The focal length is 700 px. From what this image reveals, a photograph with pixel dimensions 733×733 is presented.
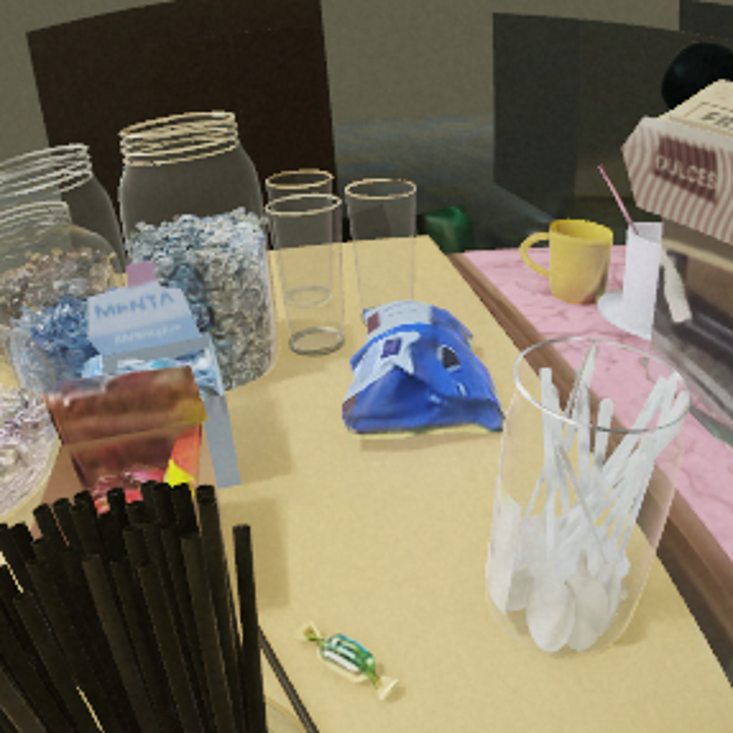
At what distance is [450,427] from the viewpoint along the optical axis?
21.31 inches

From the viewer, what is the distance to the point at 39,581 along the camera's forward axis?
178mm

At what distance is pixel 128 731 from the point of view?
0.199 m

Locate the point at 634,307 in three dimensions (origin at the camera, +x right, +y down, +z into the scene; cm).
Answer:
(27.7, -7.0, 70.0)

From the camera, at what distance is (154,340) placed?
0.532 meters

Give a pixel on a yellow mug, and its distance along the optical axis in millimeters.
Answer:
(568, 243), 750 millimeters

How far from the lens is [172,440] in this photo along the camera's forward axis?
1.483ft

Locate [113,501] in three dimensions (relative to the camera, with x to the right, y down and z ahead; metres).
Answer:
(-0.076, 0.039, 0.198)

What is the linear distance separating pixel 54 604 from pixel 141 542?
3.2 centimetres

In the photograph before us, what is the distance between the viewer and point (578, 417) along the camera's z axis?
0.365 m

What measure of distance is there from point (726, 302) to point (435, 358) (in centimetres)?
23.0

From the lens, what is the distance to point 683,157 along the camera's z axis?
0.444 meters

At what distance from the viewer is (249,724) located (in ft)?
0.716

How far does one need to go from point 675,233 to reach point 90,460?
0.456 m
